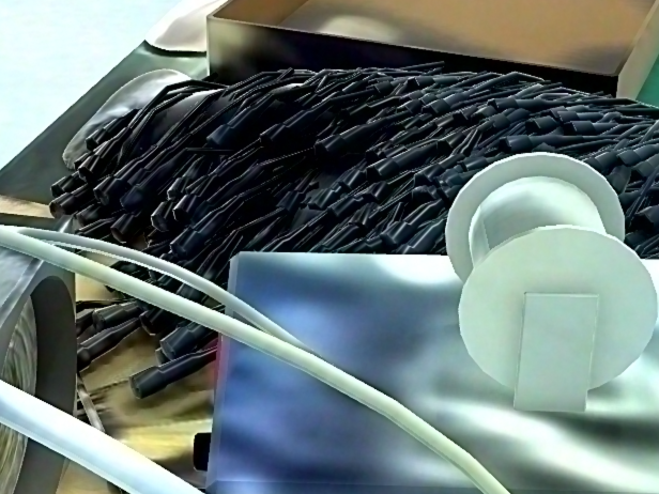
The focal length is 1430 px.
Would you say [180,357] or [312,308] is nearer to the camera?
[312,308]

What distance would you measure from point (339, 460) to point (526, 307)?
71 mm

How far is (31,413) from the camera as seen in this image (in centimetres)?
39.9

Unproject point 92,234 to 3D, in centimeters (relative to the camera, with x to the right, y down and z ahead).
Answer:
(-12.9, -0.6, 77.4)

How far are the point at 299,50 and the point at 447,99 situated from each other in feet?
0.654

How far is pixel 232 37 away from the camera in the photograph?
3.180 feet

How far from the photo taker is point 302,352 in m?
0.367

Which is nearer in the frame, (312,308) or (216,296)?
(216,296)

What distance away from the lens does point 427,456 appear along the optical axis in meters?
0.422

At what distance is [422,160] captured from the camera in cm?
73.1

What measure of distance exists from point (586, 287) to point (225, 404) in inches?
4.49

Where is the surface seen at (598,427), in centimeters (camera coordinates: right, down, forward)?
(8.0, 5.3, 43.7)

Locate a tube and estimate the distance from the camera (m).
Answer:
(205, 287), 0.419 m

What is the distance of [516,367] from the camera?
0.440m

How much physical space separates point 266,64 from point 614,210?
529 mm

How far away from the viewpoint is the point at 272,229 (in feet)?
2.385

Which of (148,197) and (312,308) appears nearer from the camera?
(312,308)

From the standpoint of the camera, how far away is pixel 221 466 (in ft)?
1.359
